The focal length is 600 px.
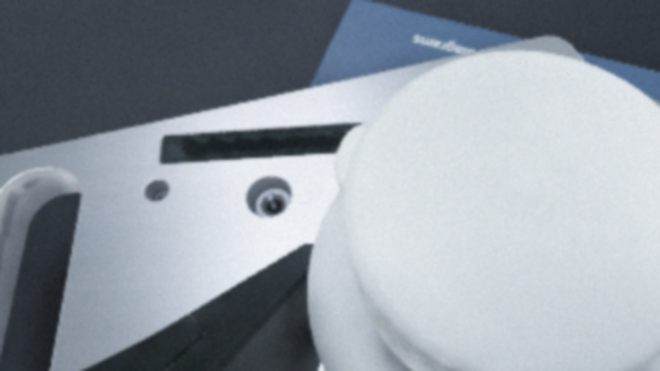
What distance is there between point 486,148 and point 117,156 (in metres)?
0.178

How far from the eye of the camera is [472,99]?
6.7 cm

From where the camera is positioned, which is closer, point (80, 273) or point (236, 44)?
point (80, 273)

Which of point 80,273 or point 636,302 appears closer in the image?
point 636,302

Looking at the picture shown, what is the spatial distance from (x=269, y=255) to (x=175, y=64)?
160mm

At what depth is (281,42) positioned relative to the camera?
12.42 inches

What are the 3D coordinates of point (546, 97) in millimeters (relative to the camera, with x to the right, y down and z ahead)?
(25, -10, 66)

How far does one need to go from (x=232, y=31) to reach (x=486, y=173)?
11.01 inches

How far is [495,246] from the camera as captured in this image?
0.059 meters

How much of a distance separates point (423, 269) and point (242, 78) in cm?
26.2

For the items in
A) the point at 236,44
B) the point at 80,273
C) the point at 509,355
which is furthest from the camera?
the point at 236,44

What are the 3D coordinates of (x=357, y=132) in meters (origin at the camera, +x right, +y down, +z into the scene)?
(0.003, -0.006, 0.068)

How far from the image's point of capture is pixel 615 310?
0.054 meters

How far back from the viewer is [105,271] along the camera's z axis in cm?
19.9

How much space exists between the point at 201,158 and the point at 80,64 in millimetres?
147

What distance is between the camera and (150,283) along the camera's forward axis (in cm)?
19.5

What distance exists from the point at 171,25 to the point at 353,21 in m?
0.117

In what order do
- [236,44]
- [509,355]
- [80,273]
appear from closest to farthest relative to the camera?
1. [509,355]
2. [80,273]
3. [236,44]

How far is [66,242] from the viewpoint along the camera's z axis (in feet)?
0.916

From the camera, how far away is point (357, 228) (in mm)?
61

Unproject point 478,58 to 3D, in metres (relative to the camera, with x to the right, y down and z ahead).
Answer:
(0.018, -0.015, 0.069)

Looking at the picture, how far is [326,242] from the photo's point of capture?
0.086 metres
